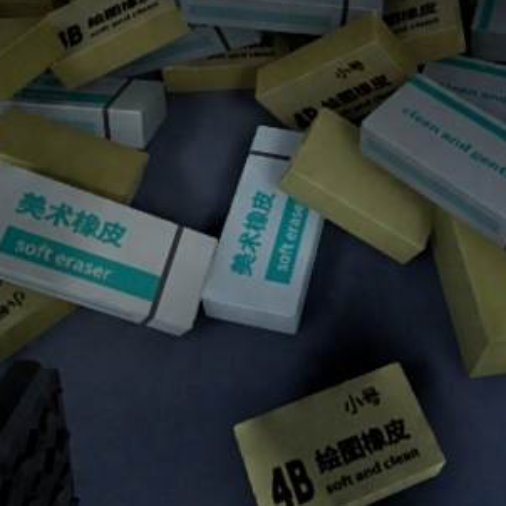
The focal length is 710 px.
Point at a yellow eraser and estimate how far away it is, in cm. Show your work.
Location: (305, 444)
Edge pixels: (251, 486), (425, 416)
Apparent size = √((425 - 251)² + (486 - 416)²) = 188 px
True size ≈ 3.7 cm
Depth = focal length · true size / apparent size = 710 · 3.7 / 188 = 14.0 cm
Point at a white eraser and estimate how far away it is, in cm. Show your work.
Location: (139, 268)
Edge pixels: (69, 301), (104, 197)
Apparent size = √((104 - 69)² + (301 - 197)²) = 110 px
True size ≈ 2.3 cm
Depth = focal length · true size / apparent size = 710 · 2.3 / 110 = 14.8 cm
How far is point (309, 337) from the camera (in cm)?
16.4
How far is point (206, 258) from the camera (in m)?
0.162
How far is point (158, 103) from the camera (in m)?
0.193
